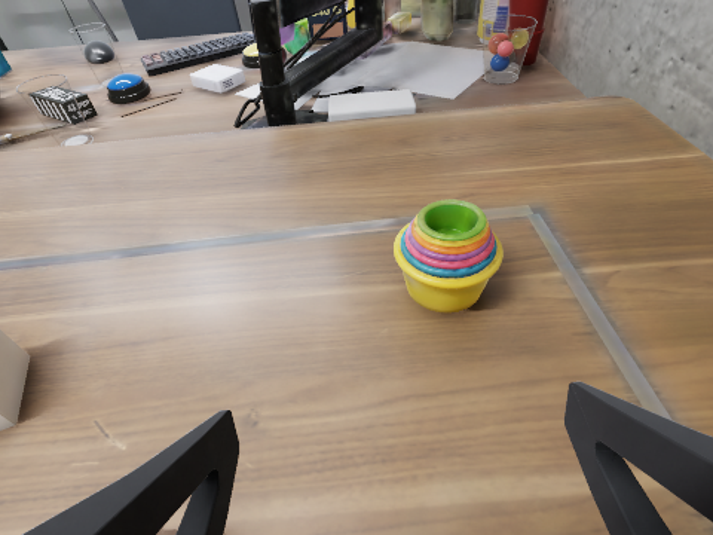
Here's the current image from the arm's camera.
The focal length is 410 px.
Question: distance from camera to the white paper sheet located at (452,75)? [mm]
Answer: 842

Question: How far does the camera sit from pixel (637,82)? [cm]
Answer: 59.8

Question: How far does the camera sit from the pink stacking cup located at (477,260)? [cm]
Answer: 30.4

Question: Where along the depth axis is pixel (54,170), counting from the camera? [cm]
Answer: 57.8

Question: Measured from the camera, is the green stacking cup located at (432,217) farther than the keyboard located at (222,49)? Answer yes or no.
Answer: No

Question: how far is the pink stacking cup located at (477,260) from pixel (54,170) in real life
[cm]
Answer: 59.1

